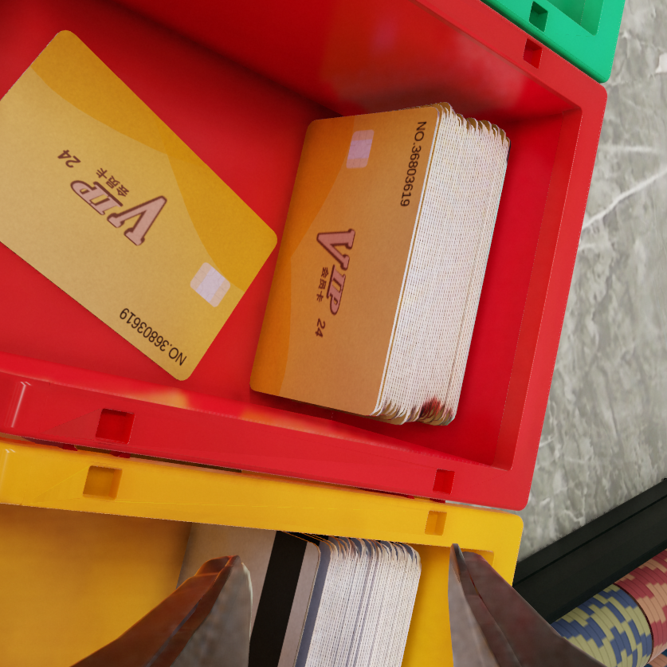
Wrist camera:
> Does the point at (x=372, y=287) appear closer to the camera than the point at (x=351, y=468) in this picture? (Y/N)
N.
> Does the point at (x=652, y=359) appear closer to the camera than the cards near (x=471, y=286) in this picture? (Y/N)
N.
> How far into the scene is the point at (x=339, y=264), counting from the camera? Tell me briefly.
Around 26cm.
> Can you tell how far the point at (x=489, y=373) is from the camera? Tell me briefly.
Roughly 25cm.
